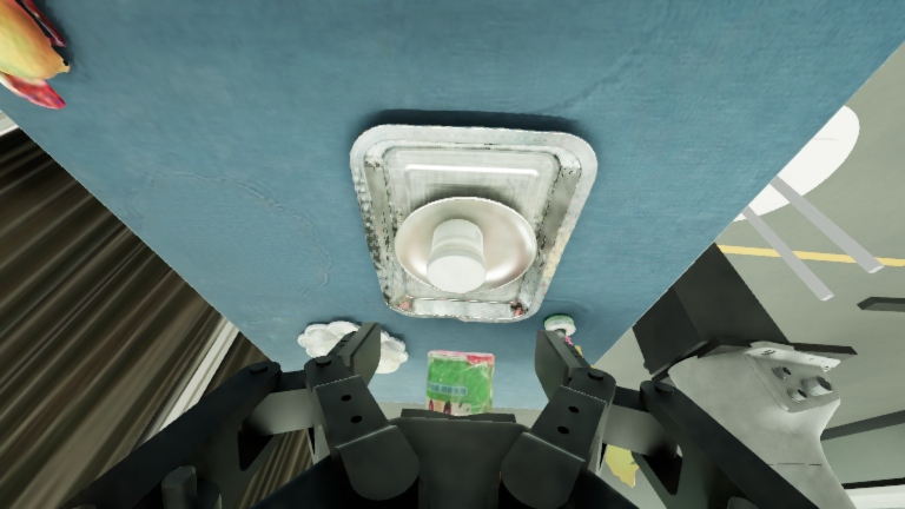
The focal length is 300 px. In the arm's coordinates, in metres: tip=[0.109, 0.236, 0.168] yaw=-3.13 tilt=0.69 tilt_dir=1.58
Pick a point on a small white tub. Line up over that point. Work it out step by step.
Small white tub: pixel (460, 230)
Going straight down, the gripper lands at: (463, 173)
Gap right in the picture ≈ -0.001 m
Gap up in the picture ≈ -0.045 m
Picture right, in the arm's axes = (cos(yaw), sin(yaw)) = (cos(-3.13), sin(-3.13)) = (-1.000, -0.012)
Picture up, in the arm's axes = (-sin(yaw), cos(yaw)) = (0.012, -1.000)
Move = gap right × picture right + gap up × picture up = -0.001 × (-1.000, -0.012) + (-0.045) × (0.012, -1.000) = (0.000, 0.045) m
Goal = tip + move = (0.109, 0.236) + (0.000, 0.045) = (0.109, 0.281) m
Distance to move = √(0.000² + 0.045²) = 0.045 m
Lined up to begin with (within 0.02 m)? 0.045 ≥ 0.02, so no
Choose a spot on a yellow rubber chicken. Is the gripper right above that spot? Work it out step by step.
Yellow rubber chicken: pixel (31, 54)
Going straight down, the gripper lands at: (463, 173)
Gap right in the picture ≈ -0.250 m
Gap up in the picture ≈ 0.084 m
Picture right, in the arm's axes = (cos(yaw), sin(yaw)) = (cos(-3.13), sin(-3.13)) = (-1.000, -0.012)
Picture up, in the arm's axes = (-sin(yaw), cos(yaw)) = (0.012, -1.000)
Move = gap right × picture right + gap up × picture up = -0.250 × (-1.000, -0.012) + 0.084 × (0.012, -1.000) = (0.251, -0.081) m
Goal = tip + move = (0.109, 0.236) + (0.251, -0.081) = (0.360, 0.155) m
Distance to move = √(0.251² + (-0.081)²) = 0.264 m
Lined up (within 0.02 m)? 0.264 ≥ 0.02, so no
